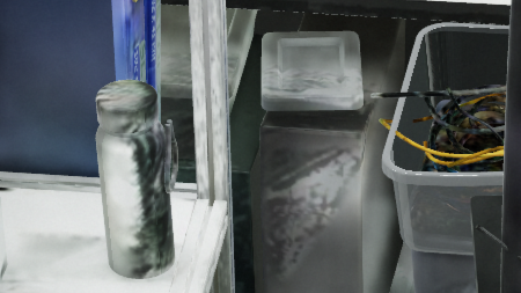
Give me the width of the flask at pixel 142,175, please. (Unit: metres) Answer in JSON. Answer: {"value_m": 0.09}
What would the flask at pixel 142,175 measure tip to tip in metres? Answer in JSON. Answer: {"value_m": 0.24}
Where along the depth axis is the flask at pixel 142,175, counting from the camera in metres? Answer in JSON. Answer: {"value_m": 2.50}
